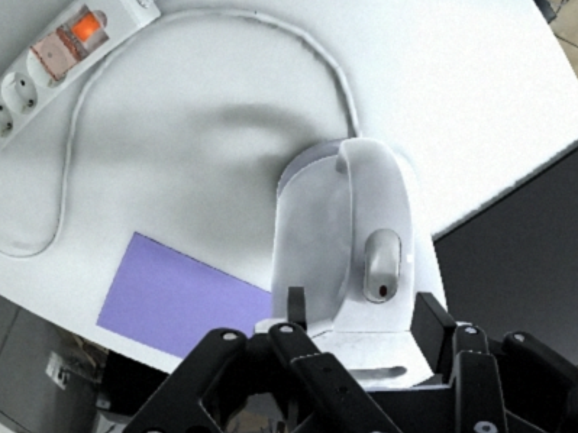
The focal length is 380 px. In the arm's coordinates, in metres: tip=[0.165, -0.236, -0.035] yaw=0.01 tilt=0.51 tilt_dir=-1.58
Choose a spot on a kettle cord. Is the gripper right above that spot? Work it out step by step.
Kettle cord: at (136, 35)
Going straight down, the gripper lands at: (356, 286)
Offset right in the picture ≈ -0.158 m
Offset up in the picture ≈ 0.077 m
Picture right, in the arm's axes = (cos(yaw), sin(yaw)) = (cos(0.01), sin(0.01)) = (1.000, 0.010)
Picture up, in the arm's axes = (-sin(yaw), cos(yaw)) = (-0.010, 1.000)
Move = offset right × picture right + offset up × picture up = -0.158 × (1.000, 0.010) + 0.077 × (-0.010, 1.000) = (-0.159, 0.075) m
Target = tip + move = (0.165, -0.236) + (-0.159, 0.075) = (0.006, -0.161) m
Length of the move = √((-0.159)² + 0.075²) = 0.176 m
Lined up (within 0.02 m)? 0.176 ≥ 0.02, so no
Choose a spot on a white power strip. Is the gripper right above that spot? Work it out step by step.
White power strip: at (51, 48)
Going straight down, the gripper lands at: (356, 286)
Offset right in the picture ≈ -0.207 m
Offset up in the picture ≈ 0.087 m
Picture right, in the arm's axes = (cos(yaw), sin(yaw)) = (cos(0.01), sin(0.01)) = (1.000, 0.010)
Picture up, in the arm's axes = (-sin(yaw), cos(yaw)) = (-0.010, 1.000)
Move = offset right × picture right + offset up × picture up = -0.207 × (1.000, 0.010) + 0.087 × (-0.010, 1.000) = (-0.208, 0.085) m
Target = tip + move = (0.165, -0.236) + (-0.208, 0.085) = (-0.043, -0.151) m
Length of the move = √((-0.208)² + 0.085²) = 0.225 m
Lined up (within 0.02 m)? 0.225 ≥ 0.02, so no
